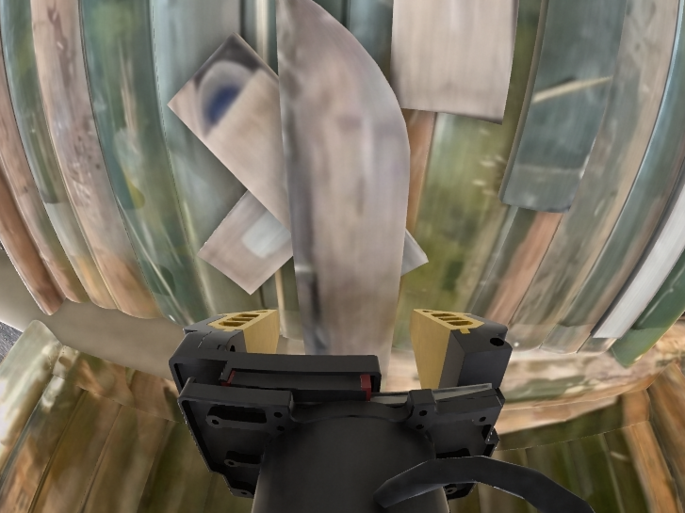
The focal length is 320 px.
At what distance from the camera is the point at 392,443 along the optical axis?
0.07 meters

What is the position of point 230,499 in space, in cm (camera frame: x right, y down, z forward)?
(-8.5, 18.5, 18.8)

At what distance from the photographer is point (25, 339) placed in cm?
22.6

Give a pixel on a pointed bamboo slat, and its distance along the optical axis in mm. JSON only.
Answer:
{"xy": [329, 198], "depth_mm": 142}

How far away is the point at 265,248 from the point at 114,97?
12.8 centimetres

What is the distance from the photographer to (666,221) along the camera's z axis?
0.14 m

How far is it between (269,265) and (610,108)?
21.7cm

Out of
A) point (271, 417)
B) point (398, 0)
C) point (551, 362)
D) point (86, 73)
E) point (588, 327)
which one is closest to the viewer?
point (271, 417)

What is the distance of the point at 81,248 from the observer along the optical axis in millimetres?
208

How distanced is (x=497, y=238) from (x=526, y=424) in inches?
7.71

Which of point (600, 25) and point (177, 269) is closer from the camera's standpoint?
point (600, 25)

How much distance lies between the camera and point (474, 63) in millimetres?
114

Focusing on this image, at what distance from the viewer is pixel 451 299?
0.21 m

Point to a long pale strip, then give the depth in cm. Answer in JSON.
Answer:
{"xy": [659, 266], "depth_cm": 16.5}

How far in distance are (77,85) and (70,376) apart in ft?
0.94

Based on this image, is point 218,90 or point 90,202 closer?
point 218,90

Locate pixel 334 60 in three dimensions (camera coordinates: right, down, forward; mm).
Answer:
(-3, -76, 110)

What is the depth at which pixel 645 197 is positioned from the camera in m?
0.15

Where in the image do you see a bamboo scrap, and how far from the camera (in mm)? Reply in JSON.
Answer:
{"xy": [578, 19], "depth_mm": 89}

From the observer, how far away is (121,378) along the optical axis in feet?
0.82
